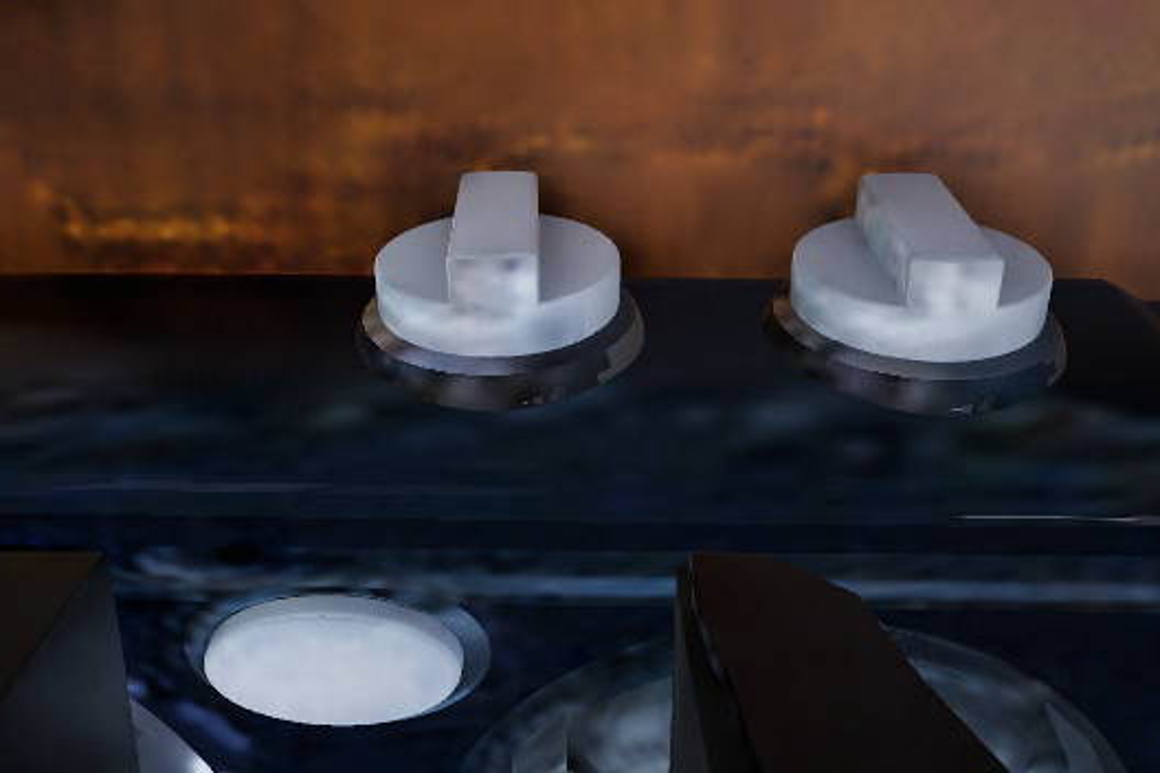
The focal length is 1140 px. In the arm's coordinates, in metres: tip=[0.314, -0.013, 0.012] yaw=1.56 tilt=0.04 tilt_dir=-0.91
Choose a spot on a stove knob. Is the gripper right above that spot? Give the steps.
Stove knob: pixel (475, 277)
Spot straight below the gripper: (451, 419)
Gap right in the image: about 0.002 m
Gap up in the image: about 0.015 m
Image right, in the arm's axes = (cos(yaw), sin(yaw)) = (cos(1.56), sin(1.56)) = (0.011, 1.000)
Image up, in the arm's axes = (-sin(yaw), cos(yaw)) = (-1.000, 0.011)
Move = gap right * image right + gap up * image up = 0.002 * (0.011, 1.000) + 0.015 * (-1.000, 0.011) = (-0.015, 0.002) m
Goal = tip + move = (0.314, -0.013) + (-0.015, 0.002) = (0.299, -0.011) m
Distance to move = sqrt((-0.015)^2 + 0.002^2) = 0.015 m
Lined up (within 0.02 m)? 0.015 < 0.02, so yes
